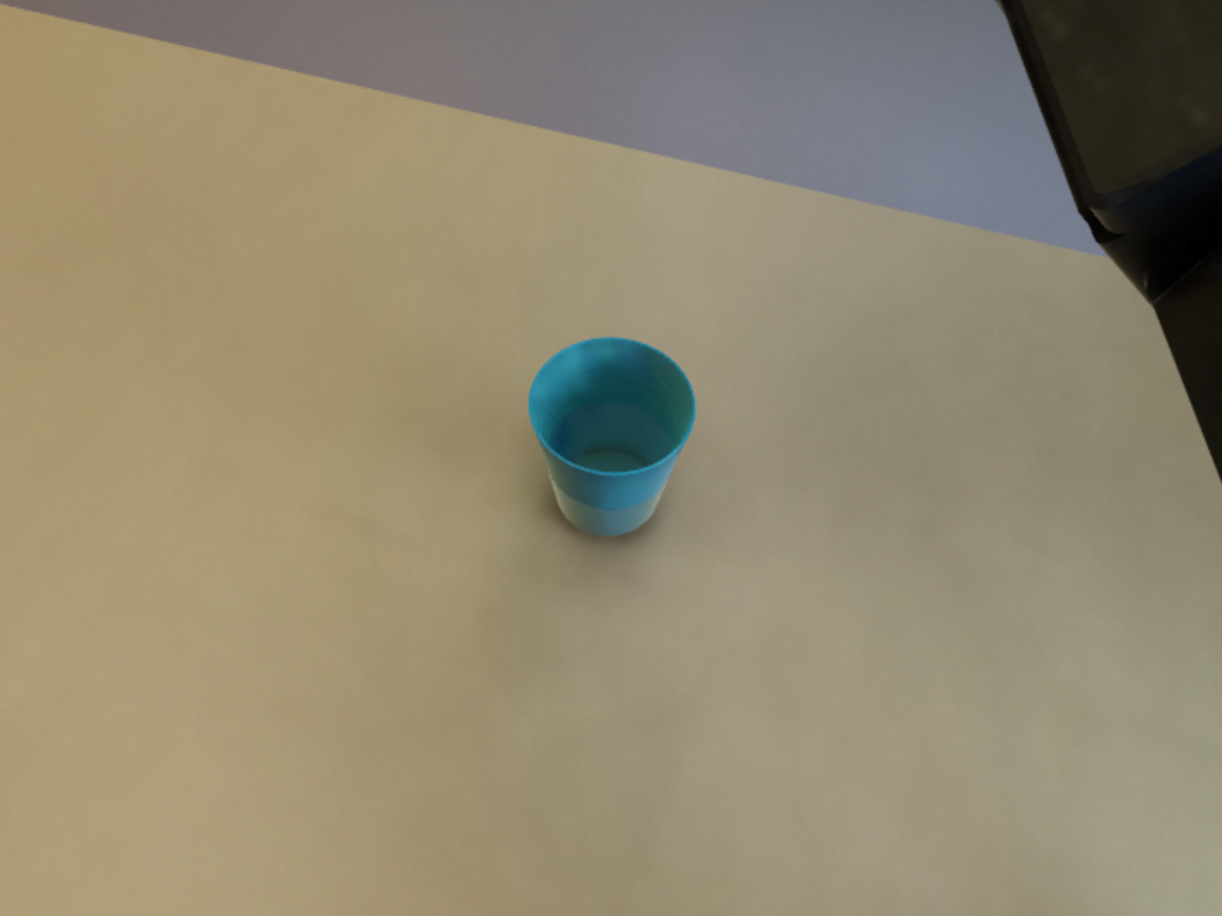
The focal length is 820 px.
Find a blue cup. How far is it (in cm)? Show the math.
Location: (598, 427)
Endpoints: (589, 338), (649, 518)
Size in the image = sqrt((649 - 589)^2 + (518 - 338)^2) = 190 px
Real size: about 9.6 cm
Distance from the camera = focal length * real size / size in the image = 820 * 9.6 / 190 = 41.4 cm
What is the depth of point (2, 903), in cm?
33.9
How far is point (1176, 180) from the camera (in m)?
0.198
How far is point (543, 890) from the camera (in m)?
0.353
